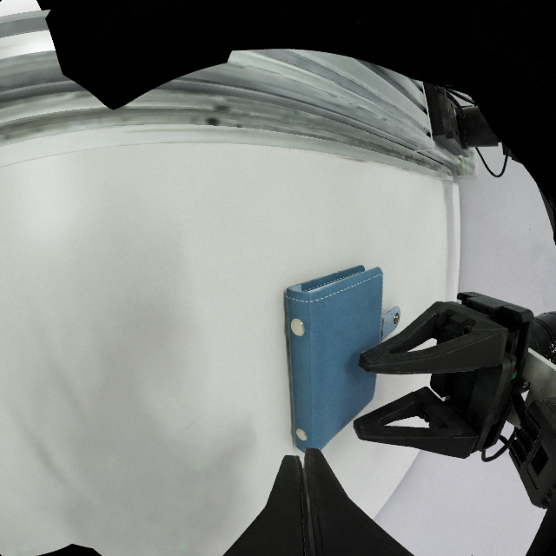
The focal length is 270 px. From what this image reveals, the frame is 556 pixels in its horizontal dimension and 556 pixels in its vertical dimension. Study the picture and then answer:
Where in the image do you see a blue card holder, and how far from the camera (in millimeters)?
[346, 302], 135 millimeters

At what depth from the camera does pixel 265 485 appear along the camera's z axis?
5.45 inches

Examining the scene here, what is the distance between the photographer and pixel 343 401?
5.88 inches

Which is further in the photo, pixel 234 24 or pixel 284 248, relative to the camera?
pixel 284 248

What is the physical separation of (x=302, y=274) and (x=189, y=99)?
99 mm

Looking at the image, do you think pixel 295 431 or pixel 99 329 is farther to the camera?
pixel 295 431

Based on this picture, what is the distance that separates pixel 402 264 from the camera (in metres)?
0.236

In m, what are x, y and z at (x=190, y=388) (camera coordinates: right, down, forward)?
(-0.035, 0.045, 0.099)

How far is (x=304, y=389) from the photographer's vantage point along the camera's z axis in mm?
130

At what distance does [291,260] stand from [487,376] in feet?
0.438

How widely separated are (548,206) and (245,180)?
108mm

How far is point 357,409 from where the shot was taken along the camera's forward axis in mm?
166

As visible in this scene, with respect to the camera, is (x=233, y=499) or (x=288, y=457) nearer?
(x=288, y=457)

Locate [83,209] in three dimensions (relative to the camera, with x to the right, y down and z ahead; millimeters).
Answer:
(-59, -21, 66)

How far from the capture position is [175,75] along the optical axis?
1.2 centimetres

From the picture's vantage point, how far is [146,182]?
79 millimetres

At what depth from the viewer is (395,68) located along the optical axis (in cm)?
1.1

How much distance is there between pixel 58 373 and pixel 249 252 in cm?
8.7
